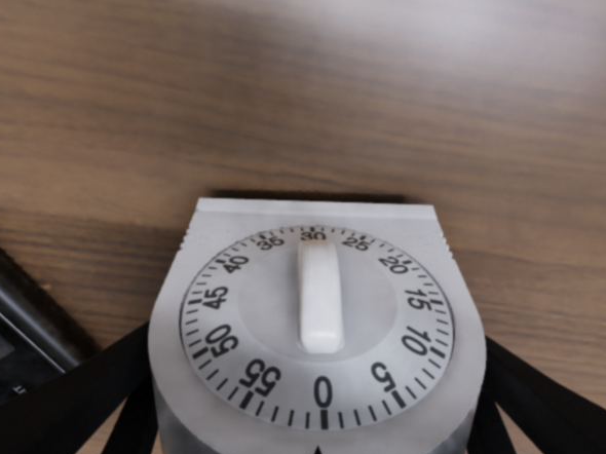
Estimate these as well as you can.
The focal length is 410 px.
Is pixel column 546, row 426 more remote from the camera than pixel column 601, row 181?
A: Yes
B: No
B
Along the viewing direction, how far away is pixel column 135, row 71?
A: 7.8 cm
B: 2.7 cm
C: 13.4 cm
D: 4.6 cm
C
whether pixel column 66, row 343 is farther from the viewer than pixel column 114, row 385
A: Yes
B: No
A
